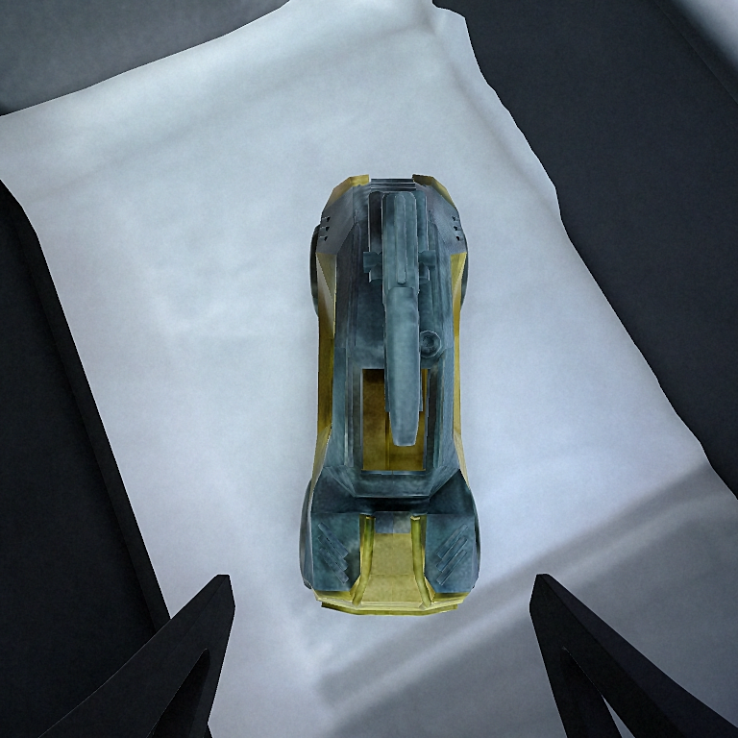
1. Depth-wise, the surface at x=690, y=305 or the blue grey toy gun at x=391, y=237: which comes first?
the blue grey toy gun at x=391, y=237
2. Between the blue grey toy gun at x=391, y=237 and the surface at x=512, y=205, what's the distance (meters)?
~0.143 m
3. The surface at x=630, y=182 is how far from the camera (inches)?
~5.7 in
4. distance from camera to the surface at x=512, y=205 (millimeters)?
~188 mm
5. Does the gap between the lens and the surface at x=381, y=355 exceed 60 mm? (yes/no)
yes
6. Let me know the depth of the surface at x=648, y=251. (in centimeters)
~14.9 cm
